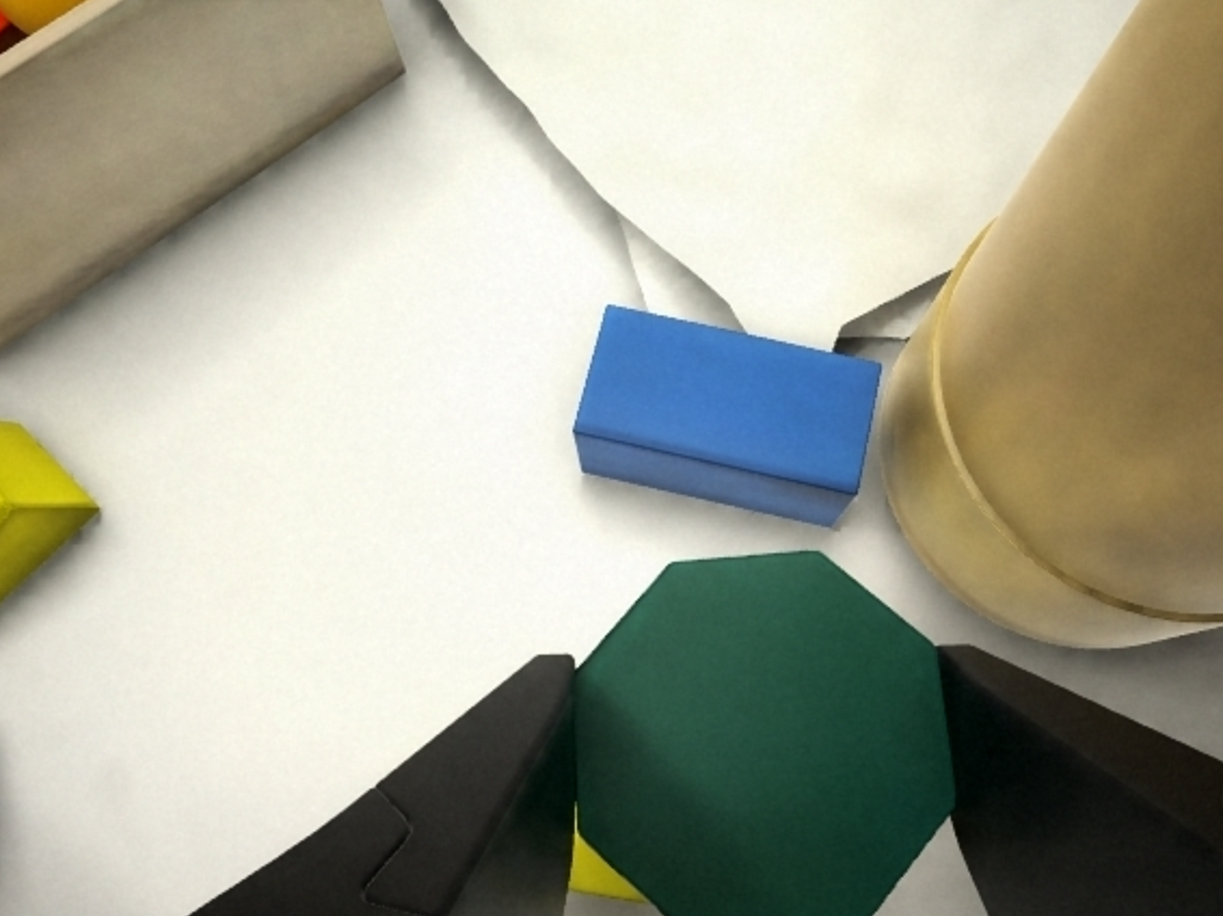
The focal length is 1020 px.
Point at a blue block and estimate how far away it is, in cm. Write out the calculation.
Position in the image: (770, 402)
Endpoints: (586, 385), (866, 448)
Size in pixels = sqrt((866 - 586)^2 + (448 - 385)^2) = 287 px
True size ≈ 5.9 cm
Distance = focal length * true size / size in pixels = 1020 * 5.9 / 287 = 21.0 cm
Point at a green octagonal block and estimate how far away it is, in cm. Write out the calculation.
Position in the image: (757, 789)
Endpoints: (574, 763), (948, 732)
Size in pixels = sqrt((948 - 574)^2 + (763 - 732)^2) = 375 px
True size ≈ 3.8 cm
Distance = focal length * true size / size in pixels = 1020 * 3.8 / 375 = 10.3 cm
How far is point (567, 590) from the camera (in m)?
0.232
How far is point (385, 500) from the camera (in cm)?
23.7
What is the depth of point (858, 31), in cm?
22.7
